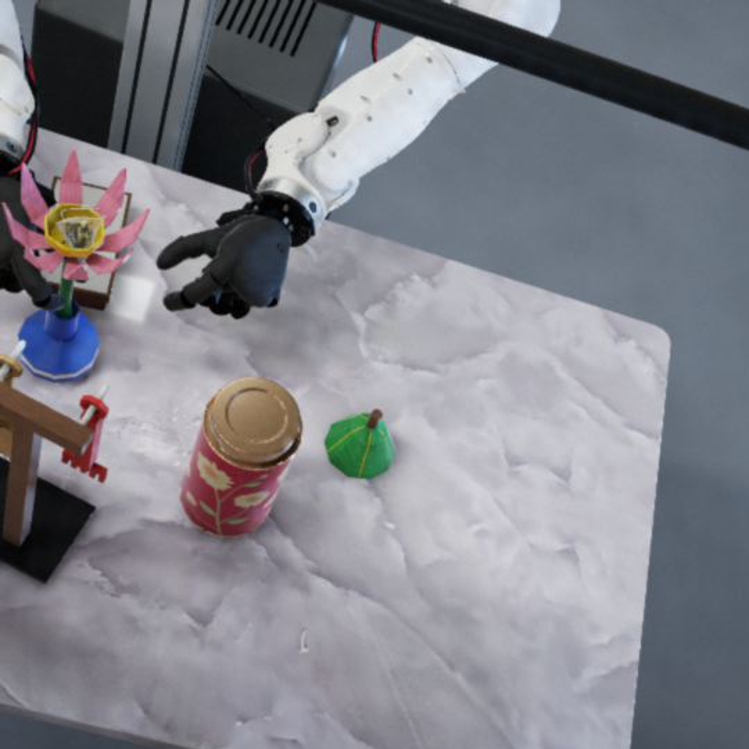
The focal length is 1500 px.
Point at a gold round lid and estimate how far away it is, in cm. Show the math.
Position in the image: (272, 425)
Endpoints: (209, 420), (300, 420)
Size in the image = 300 - 209 = 91 px
Physical size ~ 9.2 cm
Distance from the camera = focal length * physical size / size in the image = 1500 * 9.2 / 91 = 151.6 cm
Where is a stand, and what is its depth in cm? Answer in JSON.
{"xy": [49, 509], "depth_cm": 159.4}
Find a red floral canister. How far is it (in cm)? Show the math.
Position in the image: (240, 491)
Endpoints: (190, 455), (281, 485)
Size in the image = sqrt((281 - 190)**2 + (485 - 455)**2) = 96 px
Physical size ~ 10.1 cm
Distance from the camera = focal length * physical size / size in the image = 1500 * 10.1 / 96 = 157.8 cm
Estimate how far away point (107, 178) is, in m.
1.829
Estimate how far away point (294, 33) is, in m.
2.160
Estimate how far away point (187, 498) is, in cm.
162.9
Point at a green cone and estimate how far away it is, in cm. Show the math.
Position in the image: (361, 447)
Endpoints: (350, 415), (368, 479)
Size in the image = sqrt((368 - 350)**2 + (479 - 415)**2) = 66 px
Physical size ~ 7.9 cm
Distance from the camera = focal length * physical size / size in the image = 1500 * 7.9 / 66 = 179.5 cm
